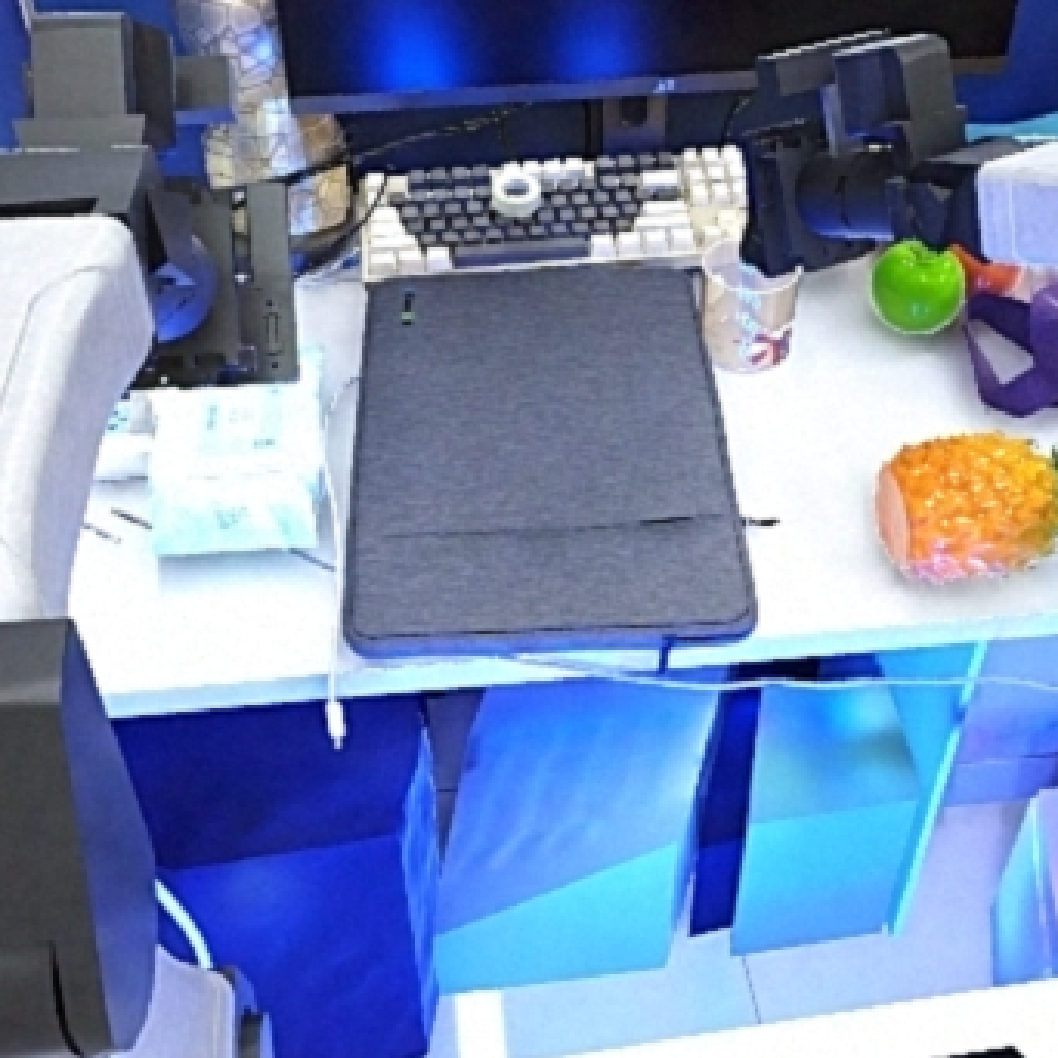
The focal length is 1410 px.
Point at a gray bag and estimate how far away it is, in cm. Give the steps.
Pixel: (595, 440)
Edge pixels: (353, 453), (732, 473)
Size in pixels = sqrt((732 - 353)^2 + (473 - 453)^2) = 380 px
Real size ≈ 28.1 cm
Depth = focal length * real size / size in pixels = 1410 * 28.1 / 380 = 104.3 cm
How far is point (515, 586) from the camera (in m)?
0.942
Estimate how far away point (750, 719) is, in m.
1.586
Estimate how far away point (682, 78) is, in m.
1.171
